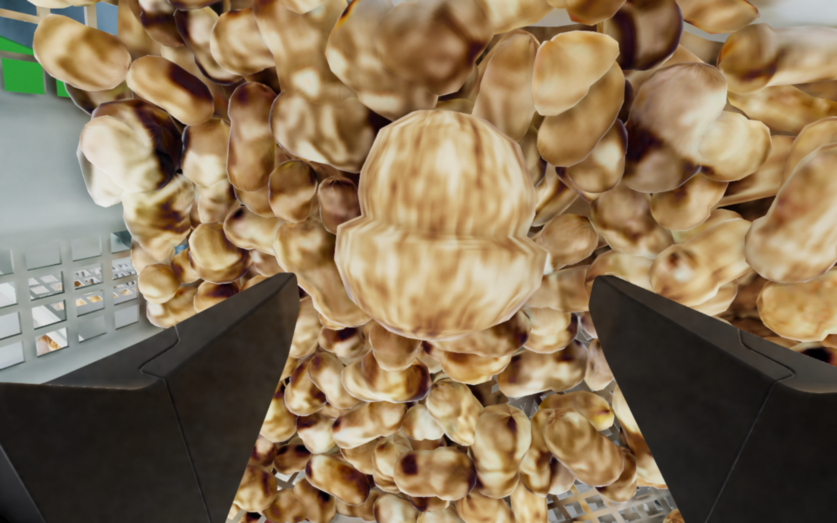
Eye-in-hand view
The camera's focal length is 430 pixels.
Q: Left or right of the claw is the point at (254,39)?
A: Left.
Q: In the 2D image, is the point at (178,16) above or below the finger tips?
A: Above.
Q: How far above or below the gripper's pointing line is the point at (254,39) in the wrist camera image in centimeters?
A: 6cm up.
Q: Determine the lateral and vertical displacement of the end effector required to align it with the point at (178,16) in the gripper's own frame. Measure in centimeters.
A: 10cm to the left, then 7cm up.
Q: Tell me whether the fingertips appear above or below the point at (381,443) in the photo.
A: Above.
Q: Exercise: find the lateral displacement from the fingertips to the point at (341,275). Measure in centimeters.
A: 3cm to the left.
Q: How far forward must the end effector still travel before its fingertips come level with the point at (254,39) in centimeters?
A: 8cm.
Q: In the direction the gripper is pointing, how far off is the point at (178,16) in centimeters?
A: 9cm.
